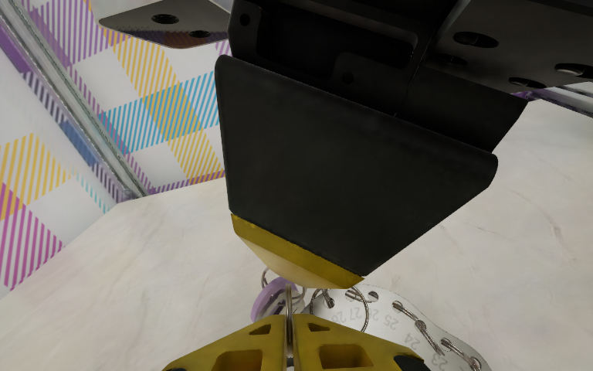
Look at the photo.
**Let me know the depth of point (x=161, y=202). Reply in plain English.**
45.8 cm or so.

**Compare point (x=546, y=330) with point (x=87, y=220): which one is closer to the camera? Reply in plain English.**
Point (x=546, y=330) is closer to the camera.

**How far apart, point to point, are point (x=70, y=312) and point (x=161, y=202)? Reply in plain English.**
Just about 20.8 cm.

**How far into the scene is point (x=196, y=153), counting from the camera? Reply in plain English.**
It's roughly 54.4 cm from the lens.

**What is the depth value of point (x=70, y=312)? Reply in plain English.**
Point (x=70, y=312) sits about 27.5 cm away.

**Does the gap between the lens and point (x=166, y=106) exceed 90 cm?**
No

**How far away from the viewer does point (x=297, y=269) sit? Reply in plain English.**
7.1 cm or so.

